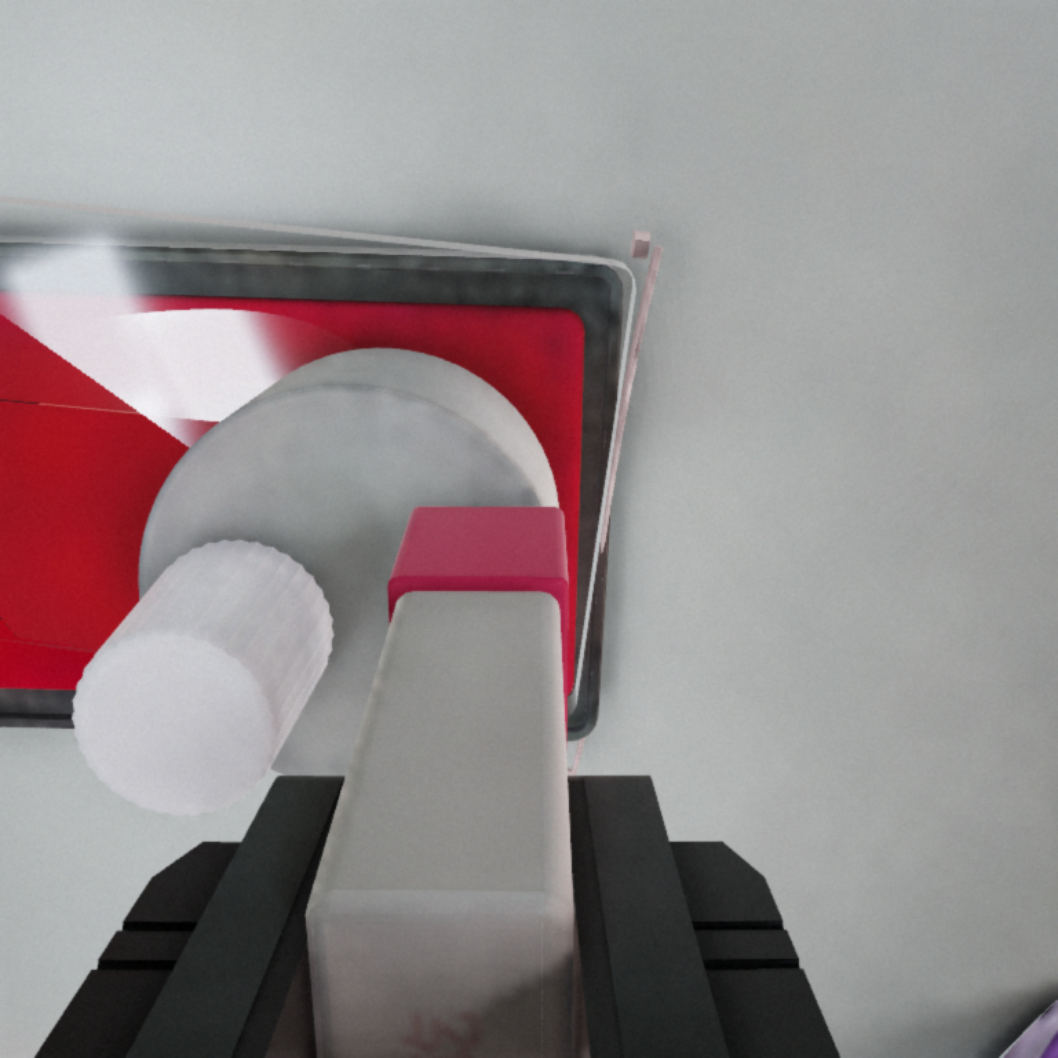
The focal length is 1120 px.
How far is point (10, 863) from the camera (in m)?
0.219
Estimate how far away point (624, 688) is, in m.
0.207
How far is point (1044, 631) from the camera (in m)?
0.203
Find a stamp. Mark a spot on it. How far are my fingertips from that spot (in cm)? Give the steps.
Where the fingertips would meet: at (464, 938), depth: about 8.2 cm
Stamp: at (401, 941), depth: about 6.1 cm
Forward = object depth - fingertip depth = 6.1 - 8.2 = -2.1 cm
Right of the fingertips: about -0.2 cm
Down from the fingertips: about -0.7 cm
Total distance = sqrt(forward^2 + right^2 + down^2) = sqrt((-2.1)^2 + (-0.2)^2 + (-0.7)^2) = 2.2 cm
